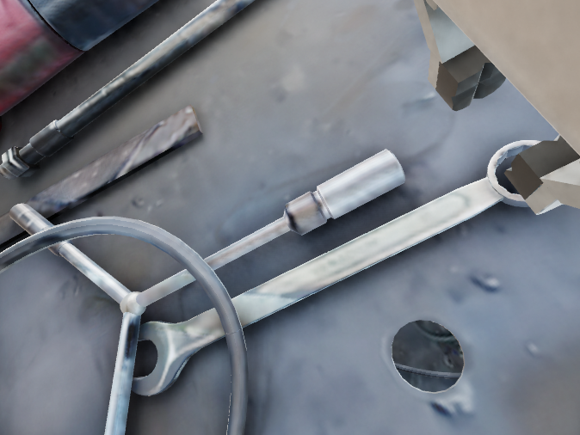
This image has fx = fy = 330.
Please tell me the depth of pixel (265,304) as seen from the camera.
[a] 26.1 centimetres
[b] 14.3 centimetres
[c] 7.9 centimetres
b
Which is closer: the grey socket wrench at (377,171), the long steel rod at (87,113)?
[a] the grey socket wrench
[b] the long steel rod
a
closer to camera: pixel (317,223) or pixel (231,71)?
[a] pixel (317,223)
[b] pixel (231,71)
a
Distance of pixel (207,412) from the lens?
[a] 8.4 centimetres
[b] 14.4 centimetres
b
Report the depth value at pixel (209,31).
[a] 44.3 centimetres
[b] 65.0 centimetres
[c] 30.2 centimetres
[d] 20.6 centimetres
d
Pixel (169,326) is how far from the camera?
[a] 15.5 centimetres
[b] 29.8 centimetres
a
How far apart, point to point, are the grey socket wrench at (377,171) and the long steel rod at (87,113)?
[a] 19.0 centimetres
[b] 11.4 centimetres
a
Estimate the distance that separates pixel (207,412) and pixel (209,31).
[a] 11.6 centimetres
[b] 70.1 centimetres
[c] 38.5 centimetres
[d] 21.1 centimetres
d
